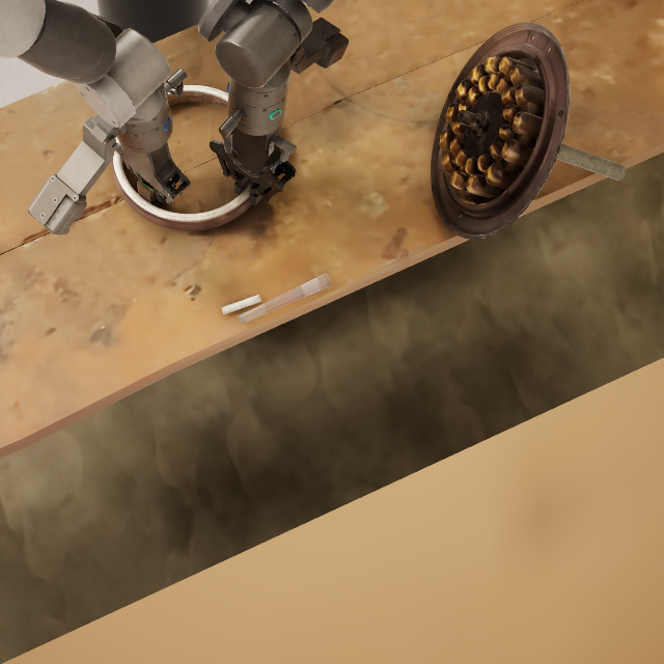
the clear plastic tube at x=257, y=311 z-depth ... 2.27 meters.
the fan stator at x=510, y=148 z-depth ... 2.19 meters.
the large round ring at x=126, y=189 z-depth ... 2.30 meters.
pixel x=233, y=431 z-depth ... 2.77 meters.
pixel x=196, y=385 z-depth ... 2.79 meters.
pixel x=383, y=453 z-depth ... 2.76 meters.
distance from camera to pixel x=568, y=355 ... 2.82 meters.
